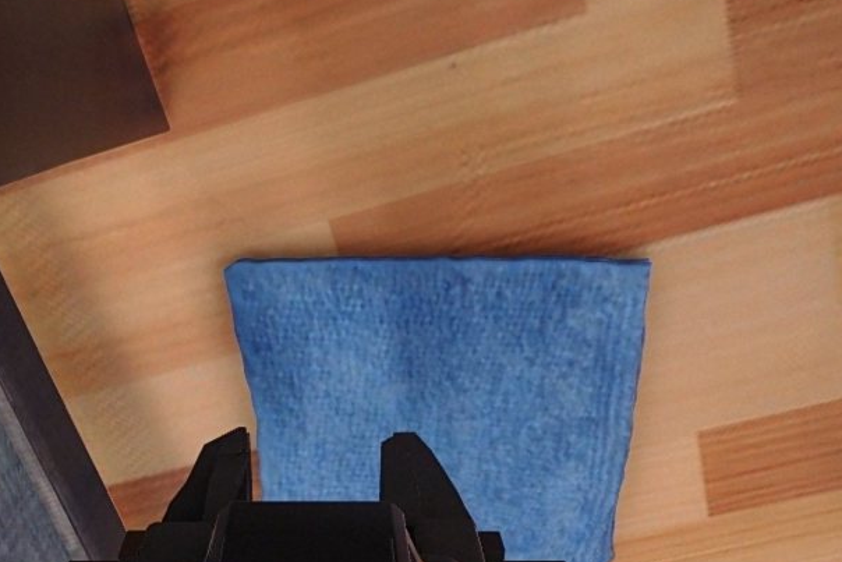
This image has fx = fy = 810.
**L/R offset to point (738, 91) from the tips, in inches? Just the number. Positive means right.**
4.0

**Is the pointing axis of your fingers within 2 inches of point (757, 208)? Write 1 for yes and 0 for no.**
0

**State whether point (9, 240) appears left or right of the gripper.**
left

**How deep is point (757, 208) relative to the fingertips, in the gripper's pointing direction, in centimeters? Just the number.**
3.5

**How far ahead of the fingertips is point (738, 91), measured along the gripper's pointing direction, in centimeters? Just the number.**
3.6

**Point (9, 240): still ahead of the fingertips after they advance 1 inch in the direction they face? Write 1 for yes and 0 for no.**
1

